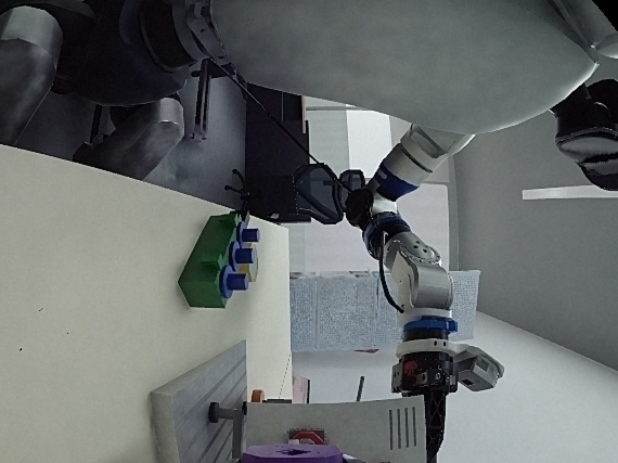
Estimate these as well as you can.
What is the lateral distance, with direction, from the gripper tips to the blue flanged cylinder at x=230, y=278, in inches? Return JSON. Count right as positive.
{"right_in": -1.6}

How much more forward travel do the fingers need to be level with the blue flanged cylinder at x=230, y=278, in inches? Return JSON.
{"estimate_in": 2.8}

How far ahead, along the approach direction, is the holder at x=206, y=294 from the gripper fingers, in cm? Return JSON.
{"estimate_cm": 6.8}

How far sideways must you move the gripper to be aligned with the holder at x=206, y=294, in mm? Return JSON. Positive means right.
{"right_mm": -56}

